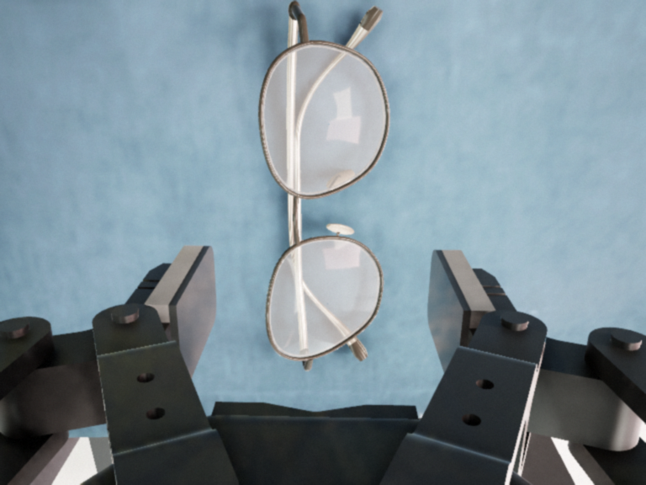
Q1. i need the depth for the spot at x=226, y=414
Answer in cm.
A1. 9.0

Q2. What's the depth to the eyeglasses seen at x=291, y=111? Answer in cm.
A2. 20.3

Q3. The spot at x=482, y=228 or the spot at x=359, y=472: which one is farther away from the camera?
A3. spot at x=482, y=228

